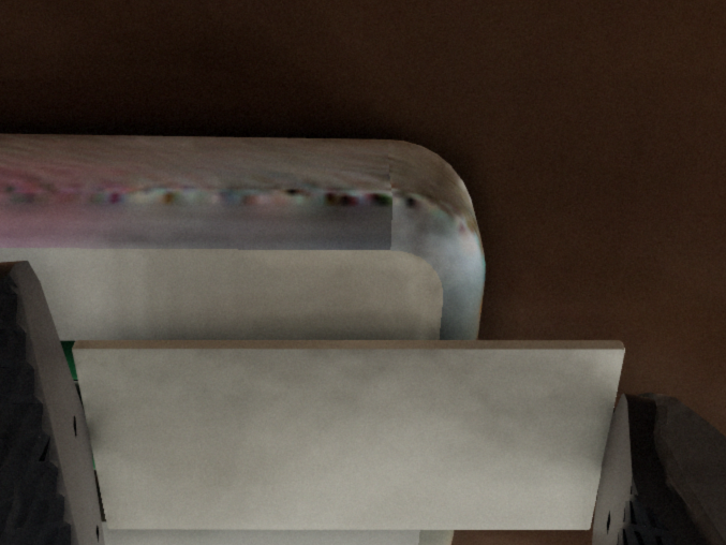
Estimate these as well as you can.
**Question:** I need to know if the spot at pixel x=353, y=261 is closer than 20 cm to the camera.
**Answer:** Yes

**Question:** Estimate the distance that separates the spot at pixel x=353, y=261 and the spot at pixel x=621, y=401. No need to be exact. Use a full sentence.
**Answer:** The spot at pixel x=353, y=261 and the spot at pixel x=621, y=401 sit about 3 cm from each other.

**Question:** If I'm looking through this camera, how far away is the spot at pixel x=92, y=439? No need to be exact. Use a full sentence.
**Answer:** The distance from the camera to the spot at pixel x=92, y=439 comes out to 9 cm.

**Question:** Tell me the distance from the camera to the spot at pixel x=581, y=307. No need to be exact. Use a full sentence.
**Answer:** The photo places the spot at pixel x=581, y=307 at a depth of 11 cm.

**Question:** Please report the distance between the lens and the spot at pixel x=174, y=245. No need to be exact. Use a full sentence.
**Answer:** From where the picture was taken, the spot at pixel x=174, y=245 is about 8 cm away.

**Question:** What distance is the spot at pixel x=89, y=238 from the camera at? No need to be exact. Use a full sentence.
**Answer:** The spot at pixel x=89, y=238 is at a depth of 8 cm.

